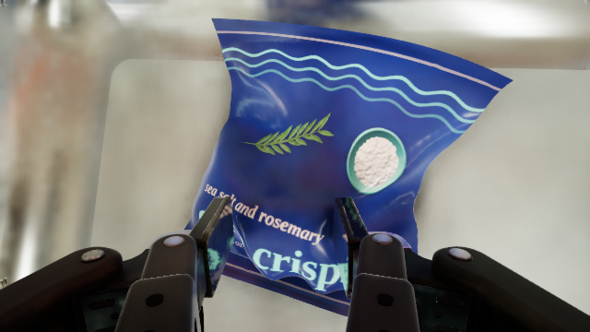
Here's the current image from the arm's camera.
Seen from the gripper's frame, the fingertips reach the spot at pixel [589, 73] by moving 16.3 cm to the right, 6.1 cm up and 5.0 cm forward.
The approach-axis offset between the TCP and the spot at pixel [2, 155] is 4.6 cm.
Measured from the fingertips in the gripper frame, the spot at pixel [523, 63] lies 13.0 cm to the right, 6.7 cm up and 5.6 cm forward.
With respect to the gripper tips, the lateral displacement of the spot at pixel [2, 155] is 15.9 cm to the left.
